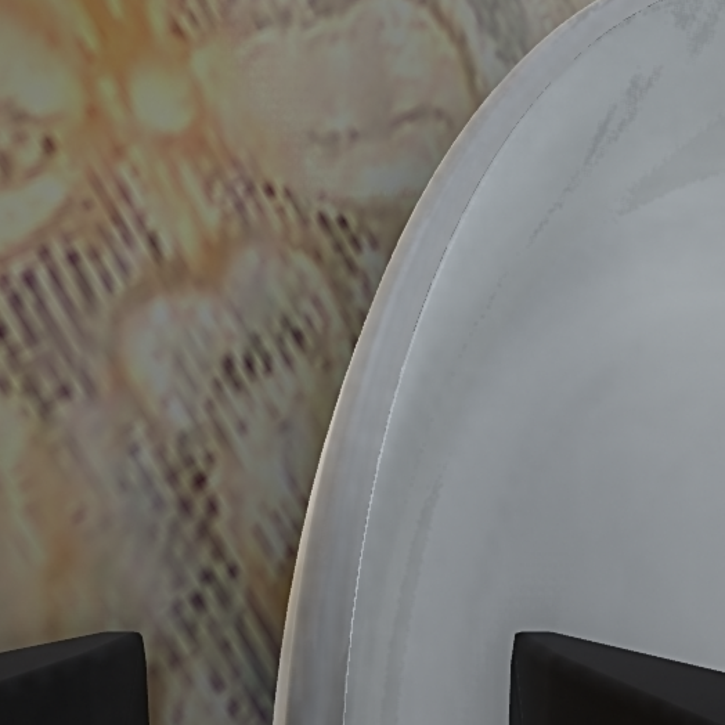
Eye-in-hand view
Q1. Find the distance between the point at (x=554, y=328) and the camera. Measure in inches. Just the number.
A1. 5.3

Q2. Would you say the point at (x=306, y=139) is behind the point at (x=336, y=606), depth-wise, from the camera's view? Answer yes or no.
A2. yes

Q3. Which is closer: the point at (x=624, y=552), the point at (x=202, y=671)?
A3. point at (x=202, y=671)

Q4. For the log: distance between the point at (x=360, y=219) and the point at (x=554, y=328)? Measure in inches. Just the number.
A4. 0.9

Q5. How far back from the lens is the point at (x=360, y=219)? Measure in inches. Just the number.
A5. 5.4

